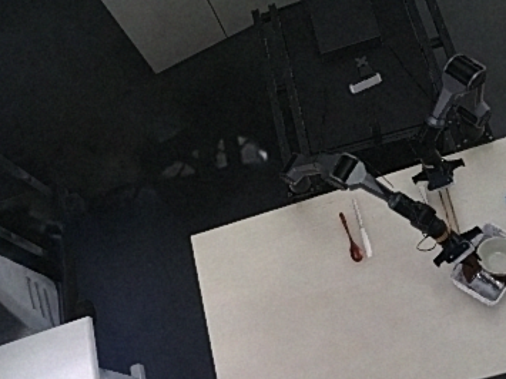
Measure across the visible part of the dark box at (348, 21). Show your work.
Physical size ~ 22.7 cm
Edges: (315, 32), (373, 14)
Size in the image = sqrt((373 - 315)**2 + (32 - 14)**2) = 61 px
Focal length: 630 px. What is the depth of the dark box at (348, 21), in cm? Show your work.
Distance from the camera = focal length * physical size / size in the image = 630 * 22.7 / 61 = 234.4 cm
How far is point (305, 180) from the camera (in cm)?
212.4
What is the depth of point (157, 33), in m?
3.289
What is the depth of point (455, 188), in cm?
207.2
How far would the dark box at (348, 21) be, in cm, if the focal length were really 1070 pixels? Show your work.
Distance from the camera = focal length * physical size / size in the image = 1070 * 22.7 / 61 = 398.2 cm
